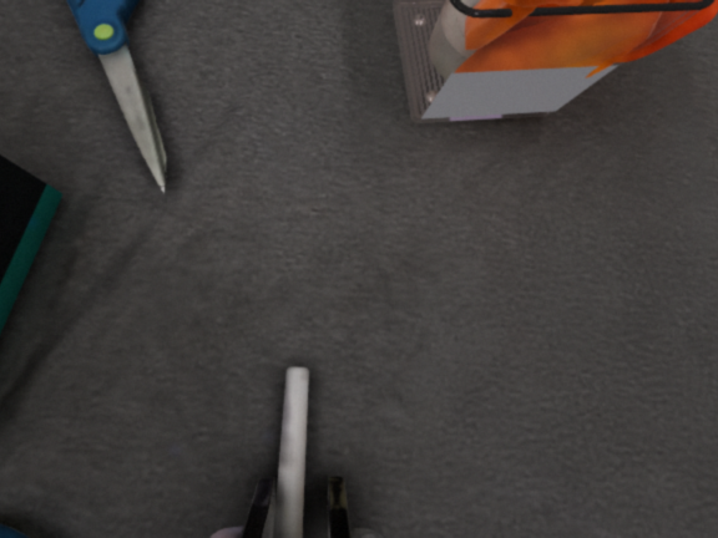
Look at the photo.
**Question:** Which sits further from the lens, the spot at column 575, row 468 or the spot at column 145, row 455?
**Answer:** Of the spot at column 145, row 455 and the spot at column 575, row 468, the one with the larger depth is the spot at column 575, row 468.

**Question:** How far off is the spot at column 367, row 118 from whoever took this picture?
**Answer:** The scene depth at the spot at column 367, row 118 is 19.9 cm.

**Question:** Which is the far one, the spot at column 222, row 110 or the spot at column 74, row 243?
**Answer:** Comparing how far the spot at column 222, row 110 and the spot at column 74, row 243 are from the camera, the farther is the spot at column 222, row 110.

**Question:** how far away is the stationery holder at column 453, row 47 from the spot at column 222, row 110
**Answer:** The segment joining the spot at column 222, row 110 and the stationery holder at column 453, row 47 has a length of 12.1 cm.

**Question:** How far back from the lens is the stationery holder at column 453, row 47?
**Answer:** Relative to the camera, the stationery holder at column 453, row 47 sits at a depth of 14.1 cm.

**Question:** Based on this photo, what's the distance between the spot at column 575, row 468 and the spot at column 74, row 243?
**Answer:** Straight-line distance, the spot at column 575, row 468 to the spot at column 74, row 243: 26.2 cm.

**Question:** What's the camera's distance to the spot at column 284, row 46?
**Answer:** The estimated depth of the spot at column 284, row 46 from the camera is 20.1 cm.

